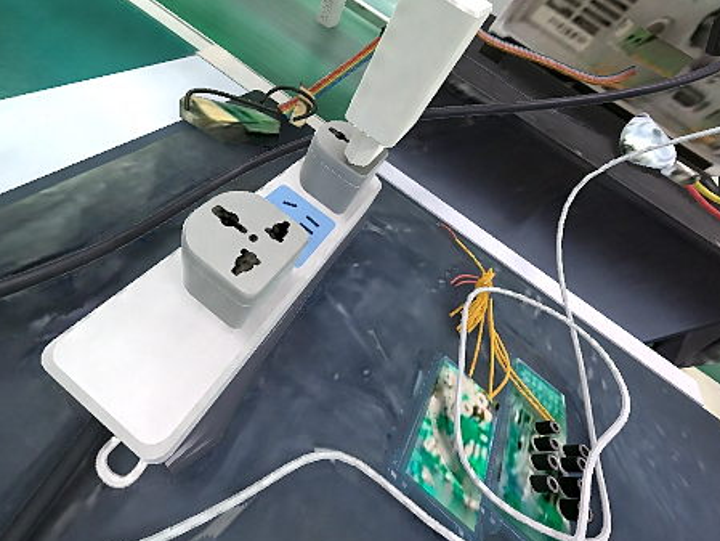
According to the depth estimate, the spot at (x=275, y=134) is 199 millimetres from the camera.
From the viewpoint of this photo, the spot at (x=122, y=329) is 95 millimetres away.
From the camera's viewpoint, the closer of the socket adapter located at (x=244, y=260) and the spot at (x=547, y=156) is the socket adapter located at (x=244, y=260).
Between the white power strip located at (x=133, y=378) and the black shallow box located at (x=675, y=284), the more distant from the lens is the black shallow box.
